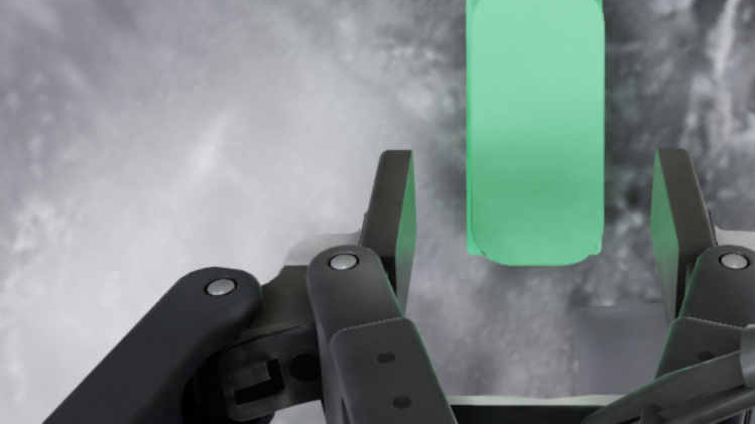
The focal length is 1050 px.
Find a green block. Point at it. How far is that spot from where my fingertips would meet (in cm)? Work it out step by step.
Where the fingertips would meet: pixel (534, 189), depth: about 21.5 cm
Green block: pixel (529, 29), depth: about 22.3 cm
Forward = object depth - fingertip depth = 22.3 - 21.5 = 0.8 cm
Right of the fingertips: about -0.1 cm
Down from the fingertips: about -3.3 cm
Total distance = sqrt(forward^2 + right^2 + down^2) = sqrt(0.8^2 + (-0.1)^2 + (-3.3)^2) = 3.4 cm
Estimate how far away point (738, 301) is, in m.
0.16
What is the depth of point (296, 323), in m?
0.16
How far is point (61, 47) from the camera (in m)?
0.26
